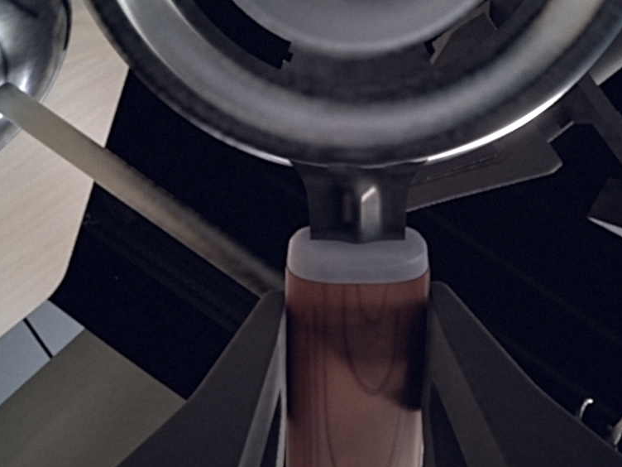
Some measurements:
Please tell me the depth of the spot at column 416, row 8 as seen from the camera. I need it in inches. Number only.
3.9
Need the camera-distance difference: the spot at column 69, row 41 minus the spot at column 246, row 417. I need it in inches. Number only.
14.9
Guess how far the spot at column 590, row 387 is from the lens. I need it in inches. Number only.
62.0
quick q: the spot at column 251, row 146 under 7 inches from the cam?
Yes.
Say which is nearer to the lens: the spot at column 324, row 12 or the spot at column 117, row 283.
spot at column 324, row 12
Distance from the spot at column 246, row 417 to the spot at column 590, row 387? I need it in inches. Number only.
65.1
